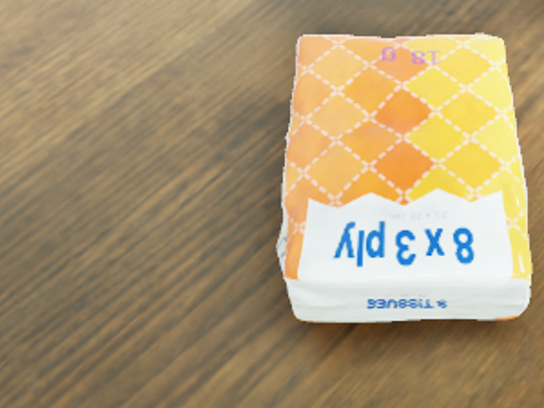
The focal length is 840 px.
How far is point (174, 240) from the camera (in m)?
0.211
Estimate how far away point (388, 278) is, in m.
0.174
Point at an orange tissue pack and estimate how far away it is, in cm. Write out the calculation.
Location: (367, 140)
Endpoints: (283, 178), (523, 178)
Size in pixels = 523 - 283 = 240 px
Actual size ≈ 5.4 cm
Depth = focal length · actual size / size in pixels = 840 · 5.4 / 240 = 18.9 cm
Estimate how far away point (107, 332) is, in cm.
19.8
